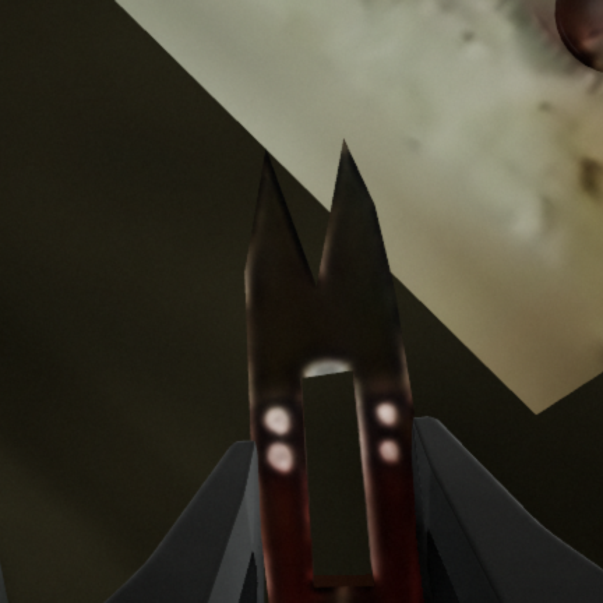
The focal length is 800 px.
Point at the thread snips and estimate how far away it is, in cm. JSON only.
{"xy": [344, 311], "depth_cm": 11.1}
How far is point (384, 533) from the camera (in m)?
0.109
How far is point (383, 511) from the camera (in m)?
0.109
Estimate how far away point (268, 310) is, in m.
0.112
